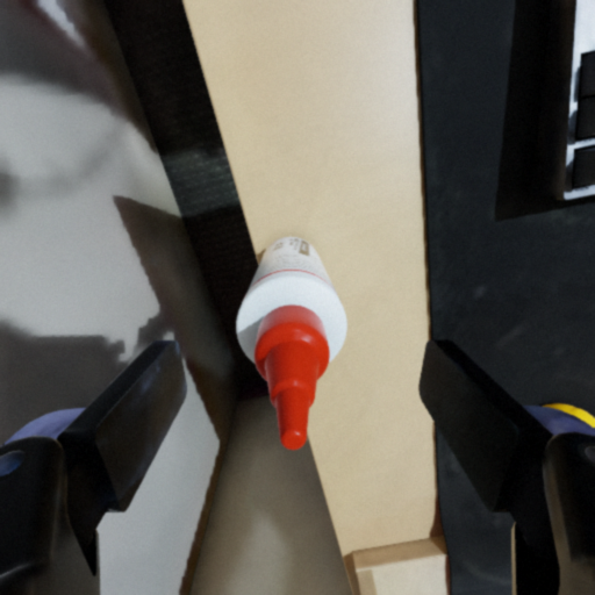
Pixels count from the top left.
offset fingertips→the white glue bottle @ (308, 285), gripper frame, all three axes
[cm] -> The displacement from the fingertips to the white glue bottle @ (308, 285) in the end-effector frame is 0.2 centimeters right, 2.1 centimeters up and 0.5 centimeters forward.
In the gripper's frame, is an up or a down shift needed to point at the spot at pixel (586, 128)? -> To aim directly at the spot at pixel (586, 128), the end effector must shift, in its own frame, up.
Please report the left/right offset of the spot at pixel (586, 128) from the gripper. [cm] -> Laterally, the spot at pixel (586, 128) lies away from the gripper tips by 14.7 centimeters right.
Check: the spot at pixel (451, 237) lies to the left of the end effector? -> Nope.
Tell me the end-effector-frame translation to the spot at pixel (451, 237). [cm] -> Using the gripper's own axes, the move from the fingertips to the spot at pixel (451, 237) is 10.4 centimeters right, 2.2 centimeters up and 10.6 centimeters forward.
